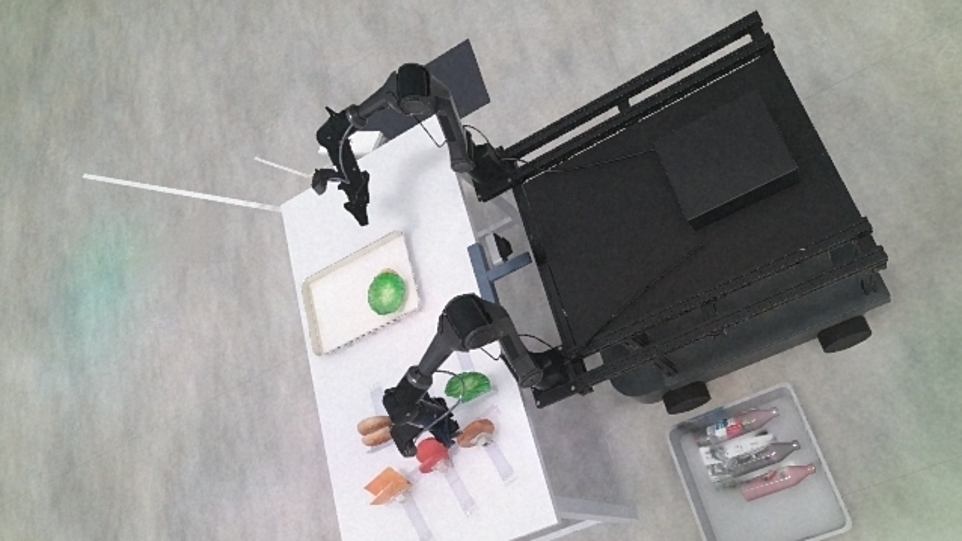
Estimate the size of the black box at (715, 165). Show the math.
Physical size ≈ 26.0 cm
Edges: (672, 187), (780, 133)
Size in the image = √((780 - 672)² + (187 - 133)²) = 121 px
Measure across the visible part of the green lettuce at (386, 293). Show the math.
Physical size ≈ 12.2 cm
Edges: (386, 271), (386, 314)
Size in the image = 314 - 271 = 43 px
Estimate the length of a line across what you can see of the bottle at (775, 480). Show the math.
Physical size ≈ 21.4 cm
Edges: (741, 493), (814, 467)
Size in the image = √((814 - 741)² + (493 - 467)²) = 77 px
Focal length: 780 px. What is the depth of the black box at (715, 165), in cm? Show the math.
Depth = focal length · physical size / size in the image = 780 · 26.0 / 121 = 167.6 cm
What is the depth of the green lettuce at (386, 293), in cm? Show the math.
Depth = focal length · physical size / size in the image = 780 · 12.2 / 43 = 221.3 cm
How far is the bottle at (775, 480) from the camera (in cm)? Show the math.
Depth = focal length · physical size / size in the image = 780 · 21.4 / 77 = 216.8 cm
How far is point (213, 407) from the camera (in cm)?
337.2
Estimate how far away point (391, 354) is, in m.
2.094
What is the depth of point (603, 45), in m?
2.948
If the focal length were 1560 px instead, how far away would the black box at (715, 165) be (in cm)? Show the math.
Depth = focal length · physical size / size in the image = 1560 · 26.0 / 121 = 335.2 cm
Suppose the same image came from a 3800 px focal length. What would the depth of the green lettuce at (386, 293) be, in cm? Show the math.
Depth = focal length · physical size / size in the image = 3800 · 12.2 / 43 = 1078.1 cm
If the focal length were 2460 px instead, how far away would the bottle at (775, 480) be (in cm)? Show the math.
Depth = focal length · physical size / size in the image = 2460 · 21.4 / 77 = 683.7 cm
